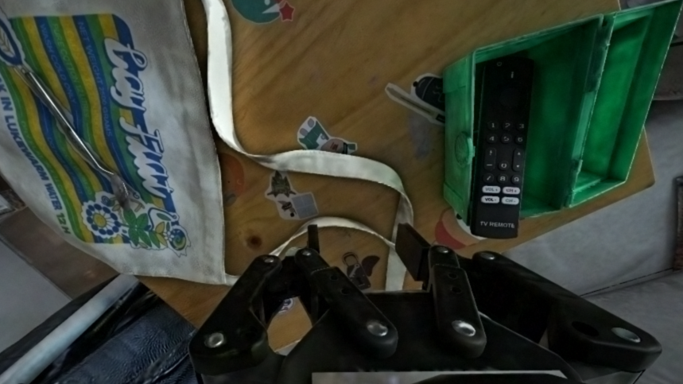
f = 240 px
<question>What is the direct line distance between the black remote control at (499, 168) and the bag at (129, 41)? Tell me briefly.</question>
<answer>The black remote control at (499, 168) and the bag at (129, 41) sit about 0.361m from each other.</answer>
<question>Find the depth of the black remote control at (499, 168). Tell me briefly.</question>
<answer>The range from the camera to the black remote control at (499, 168) is 0.207m.</answer>
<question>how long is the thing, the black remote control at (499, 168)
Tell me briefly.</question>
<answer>Judging from the image, the black remote control at (499, 168) is about 0.154m long.</answer>
